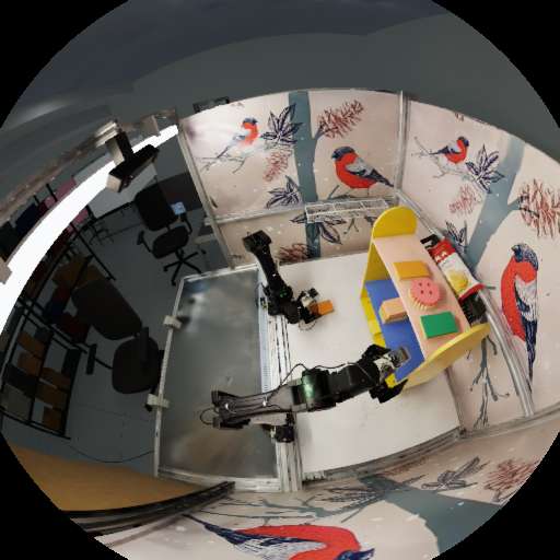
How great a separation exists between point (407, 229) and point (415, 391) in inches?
26.85

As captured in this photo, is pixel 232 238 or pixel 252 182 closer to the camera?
pixel 252 182

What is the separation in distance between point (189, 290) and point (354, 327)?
101.2 cm

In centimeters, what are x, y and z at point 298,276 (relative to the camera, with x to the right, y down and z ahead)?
(10.4, -2.2, 126.1)

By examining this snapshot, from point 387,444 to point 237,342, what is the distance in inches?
32.82

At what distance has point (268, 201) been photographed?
108.0 cm

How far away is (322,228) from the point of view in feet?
4.026

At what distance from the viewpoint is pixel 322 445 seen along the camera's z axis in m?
0.675

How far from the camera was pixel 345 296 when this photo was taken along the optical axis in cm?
111.7

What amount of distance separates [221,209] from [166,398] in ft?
3.327

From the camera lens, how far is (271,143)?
85.0cm

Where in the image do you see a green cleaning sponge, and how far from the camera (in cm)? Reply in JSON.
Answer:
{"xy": [438, 328], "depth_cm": 48.6}

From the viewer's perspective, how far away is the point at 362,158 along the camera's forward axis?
0.909 meters

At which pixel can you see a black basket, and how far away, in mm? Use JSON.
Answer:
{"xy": [477, 308], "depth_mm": 533}

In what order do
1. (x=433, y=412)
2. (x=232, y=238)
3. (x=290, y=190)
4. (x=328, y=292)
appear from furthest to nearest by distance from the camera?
1. (x=232, y=238)
2. (x=328, y=292)
3. (x=290, y=190)
4. (x=433, y=412)

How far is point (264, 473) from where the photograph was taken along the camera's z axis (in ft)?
2.056

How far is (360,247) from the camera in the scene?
135.8cm

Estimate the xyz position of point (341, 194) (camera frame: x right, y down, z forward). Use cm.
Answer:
(32.6, -45.3, 106.6)

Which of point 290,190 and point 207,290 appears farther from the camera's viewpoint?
point 207,290
